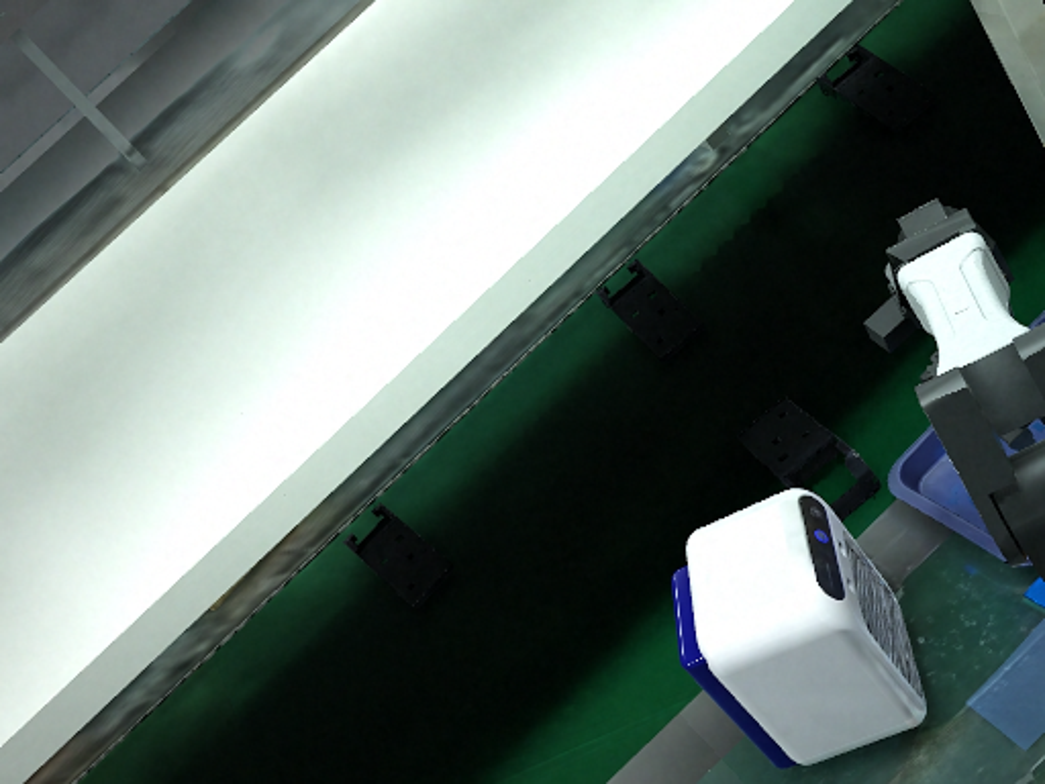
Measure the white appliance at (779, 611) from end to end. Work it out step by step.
True size ≈ 23.1 cm
Edges: (736, 512), (842, 753)
Size in pixels = √((842 - 736)² + (753 - 512)²) = 263 px
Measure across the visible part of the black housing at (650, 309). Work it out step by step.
True size ≈ 7.7 cm
Edges: (630, 330), (669, 292)
Size in pixels = √((669 - 630)² + (330 - 292)²) = 54 px
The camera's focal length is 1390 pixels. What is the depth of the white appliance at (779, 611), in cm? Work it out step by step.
Depth = focal length × true size / size in pixels = 1390 × 23.1 / 263 = 122.1 cm
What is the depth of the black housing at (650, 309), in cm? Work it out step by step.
Depth = focal length × true size / size in pixels = 1390 × 7.7 / 54 = 198.2 cm
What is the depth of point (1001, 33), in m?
1.275
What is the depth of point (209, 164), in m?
1.822
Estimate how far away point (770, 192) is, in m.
2.020
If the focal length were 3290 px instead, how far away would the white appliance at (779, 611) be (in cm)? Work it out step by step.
Depth = focal length × true size / size in pixels = 3290 × 23.1 / 263 = 289.0 cm
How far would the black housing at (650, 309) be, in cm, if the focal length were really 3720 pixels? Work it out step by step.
Depth = focal length × true size / size in pixels = 3720 × 7.7 / 54 = 530.4 cm
